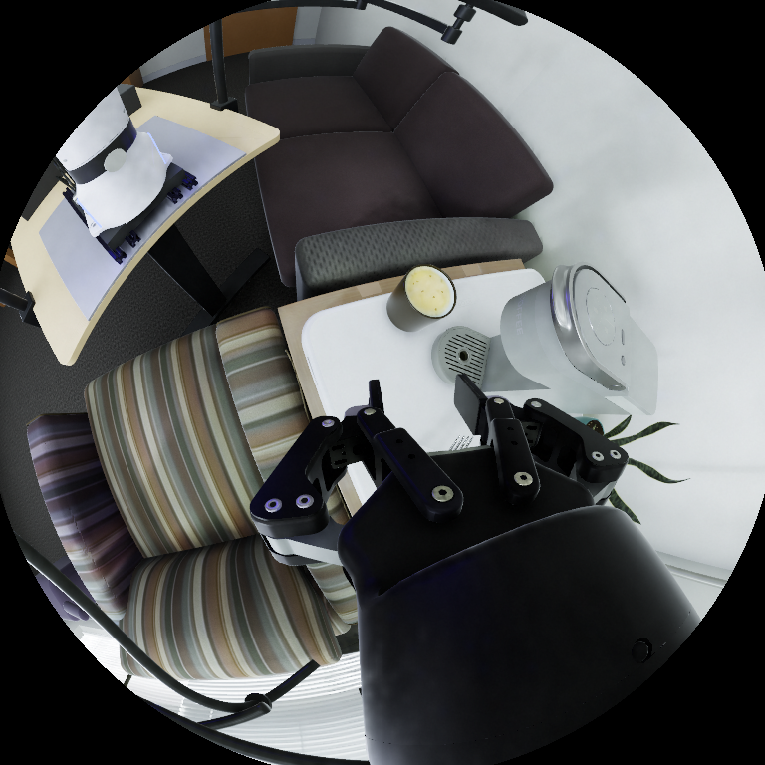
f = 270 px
would 40 cm of forward travel leave the gripper short of the drip tray grate near (463, 358)
Answer:
No.
What's the hand-relative offset to the gray coffee maker near (535, 349)? Answer in centimetres. A rough figure will do.
Answer:
Right 14 cm, up 0 cm and forward 8 cm.
Please report the left/right offset of the drip tray grate near (463, 358) from the gripper. Answer in centimetres. A rough figure will do.
Answer:
Right 15 cm.
